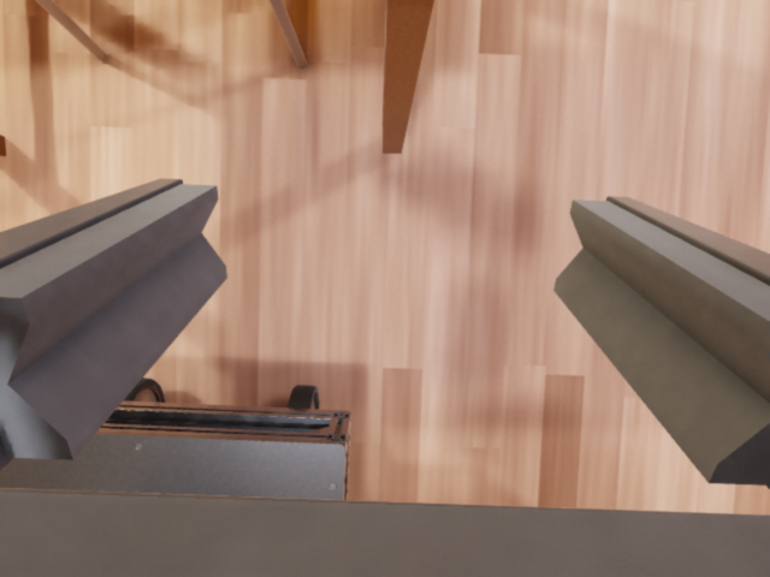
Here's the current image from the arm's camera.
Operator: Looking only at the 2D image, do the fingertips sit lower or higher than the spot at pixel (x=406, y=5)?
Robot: lower
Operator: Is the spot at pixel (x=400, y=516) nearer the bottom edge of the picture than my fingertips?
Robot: yes
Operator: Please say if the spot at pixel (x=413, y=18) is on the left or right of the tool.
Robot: right
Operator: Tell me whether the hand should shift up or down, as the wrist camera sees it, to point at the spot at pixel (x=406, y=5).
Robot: up
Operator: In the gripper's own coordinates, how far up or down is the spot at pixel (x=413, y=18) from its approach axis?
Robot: up by 9.2 centimetres
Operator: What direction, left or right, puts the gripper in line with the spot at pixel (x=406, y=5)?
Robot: right
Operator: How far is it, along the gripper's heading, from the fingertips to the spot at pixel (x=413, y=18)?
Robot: approx. 41.0 centimetres
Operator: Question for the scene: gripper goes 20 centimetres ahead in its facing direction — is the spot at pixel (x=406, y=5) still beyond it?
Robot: yes
